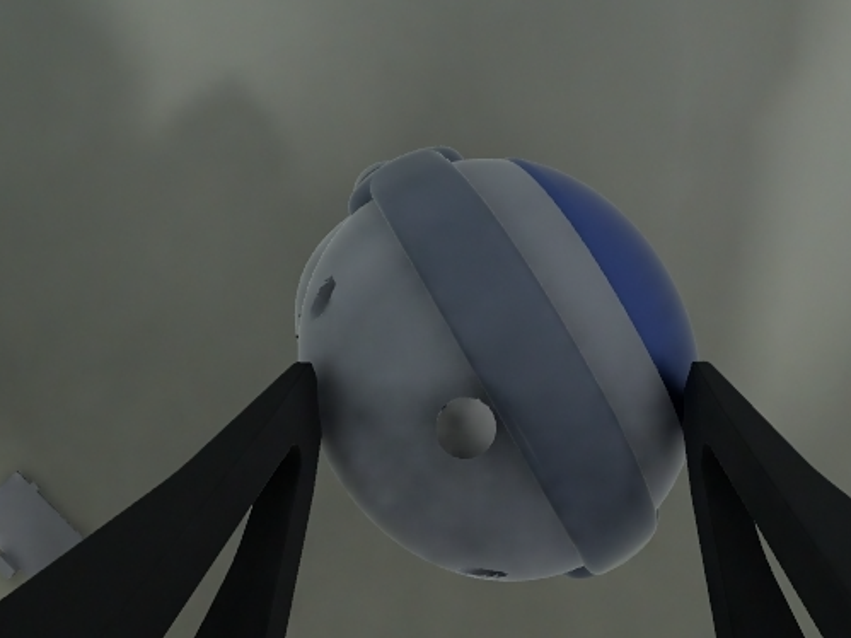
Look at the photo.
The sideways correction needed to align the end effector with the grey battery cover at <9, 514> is 23.4 cm left.
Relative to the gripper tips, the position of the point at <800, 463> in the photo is lower.
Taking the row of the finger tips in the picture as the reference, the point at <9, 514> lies below it.
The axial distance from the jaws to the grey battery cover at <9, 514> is 6.2 cm.
